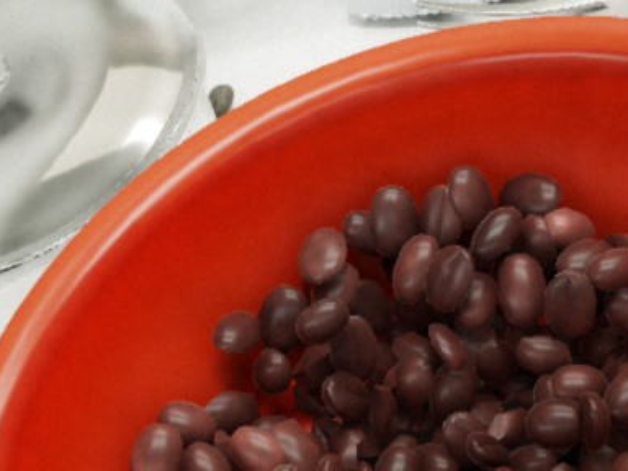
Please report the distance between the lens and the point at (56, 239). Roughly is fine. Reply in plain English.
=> Roughly 13 in from the viewpoint.
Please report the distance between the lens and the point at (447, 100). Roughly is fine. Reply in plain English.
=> Roughly 12 in from the viewpoint.
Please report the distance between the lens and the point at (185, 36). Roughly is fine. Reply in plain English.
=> Roughly 14 in from the viewpoint.
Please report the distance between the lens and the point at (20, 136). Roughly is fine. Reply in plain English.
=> Roughly 14 in from the viewpoint.
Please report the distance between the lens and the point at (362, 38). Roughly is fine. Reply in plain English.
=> Roughly 15 in from the viewpoint.
